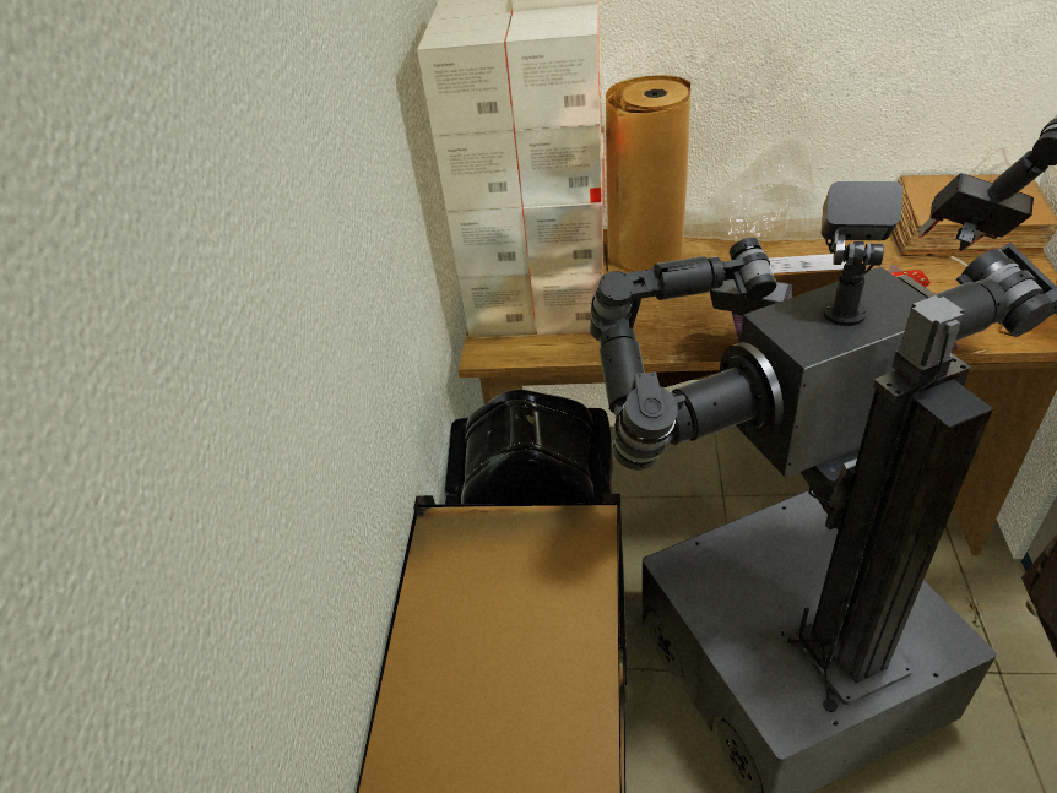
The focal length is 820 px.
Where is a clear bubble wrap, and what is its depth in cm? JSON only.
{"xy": [774, 205], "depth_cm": 207.7}
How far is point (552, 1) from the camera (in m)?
1.592
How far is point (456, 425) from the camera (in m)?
1.963
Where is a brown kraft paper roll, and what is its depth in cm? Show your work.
Location: (635, 215)
Edge pixels: (605, 173), (687, 173)
Size in the image = 687 − 605 = 82 px
Real size ≈ 19.4 cm
Depth = focal length × real size ÷ size in the image = 820 × 19.4 ÷ 82 = 194.0 cm
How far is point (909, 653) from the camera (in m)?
1.757
